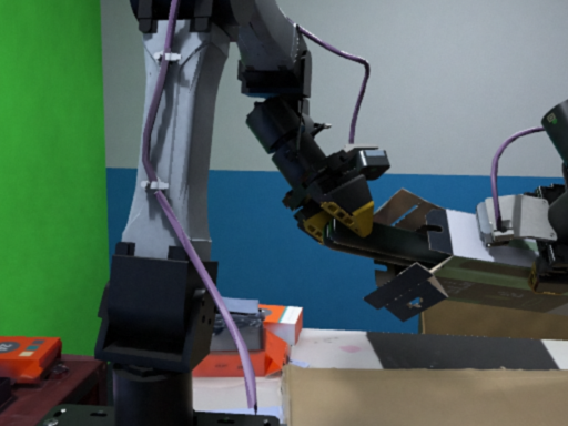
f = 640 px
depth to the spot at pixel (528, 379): 107.2cm.
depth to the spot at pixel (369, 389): 103.3cm.
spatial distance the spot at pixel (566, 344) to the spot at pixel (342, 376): 47.9cm.
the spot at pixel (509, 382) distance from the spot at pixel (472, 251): 43.2cm.
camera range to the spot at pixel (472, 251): 73.4cm.
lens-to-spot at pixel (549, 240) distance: 70.3cm.
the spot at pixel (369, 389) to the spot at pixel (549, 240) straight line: 44.3cm.
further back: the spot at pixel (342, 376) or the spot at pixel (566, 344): The spot at pixel (566, 344).
